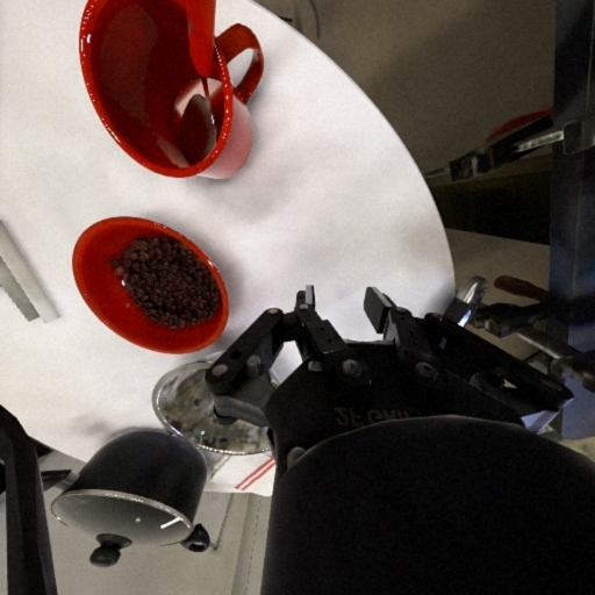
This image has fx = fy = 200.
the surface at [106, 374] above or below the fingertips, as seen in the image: below
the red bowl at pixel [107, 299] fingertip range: 271 millimeters
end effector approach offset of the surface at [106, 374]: 91 millimeters
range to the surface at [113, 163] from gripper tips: 273 millimeters
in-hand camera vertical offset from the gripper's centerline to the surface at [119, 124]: 119 millimeters up
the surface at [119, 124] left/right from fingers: 158 millimeters to the left
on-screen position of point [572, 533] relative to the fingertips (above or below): below
